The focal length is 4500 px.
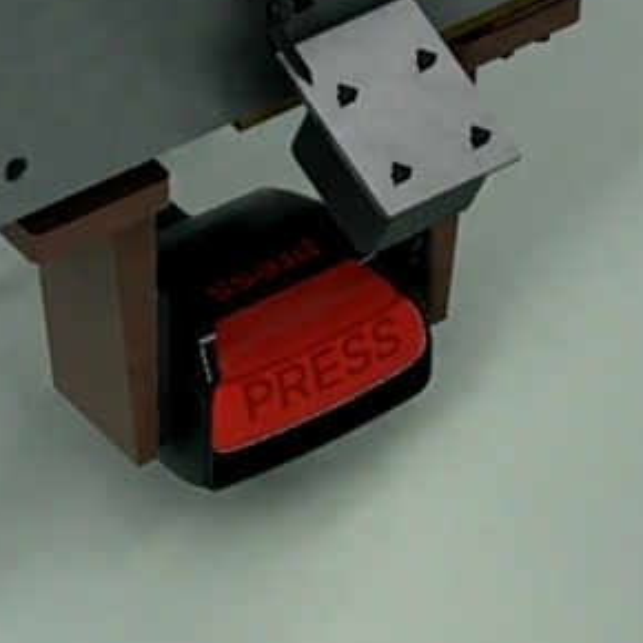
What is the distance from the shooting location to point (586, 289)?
2.818 ft

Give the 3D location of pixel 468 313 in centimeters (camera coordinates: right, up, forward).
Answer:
(2.8, 0.1, 85.3)

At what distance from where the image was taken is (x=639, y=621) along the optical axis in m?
0.792

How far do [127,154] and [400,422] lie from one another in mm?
128

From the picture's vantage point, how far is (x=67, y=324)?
775 millimetres

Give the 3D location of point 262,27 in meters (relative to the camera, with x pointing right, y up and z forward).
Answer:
(-0.009, 0.047, 0.722)

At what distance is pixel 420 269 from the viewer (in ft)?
2.616

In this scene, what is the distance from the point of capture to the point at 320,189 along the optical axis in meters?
0.732

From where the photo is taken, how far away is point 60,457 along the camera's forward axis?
2.687 feet

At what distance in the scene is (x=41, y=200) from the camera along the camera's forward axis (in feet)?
2.337

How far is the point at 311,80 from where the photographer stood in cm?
72.2

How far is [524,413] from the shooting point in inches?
32.76

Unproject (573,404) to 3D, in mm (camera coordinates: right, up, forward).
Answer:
(47, -15, 834)
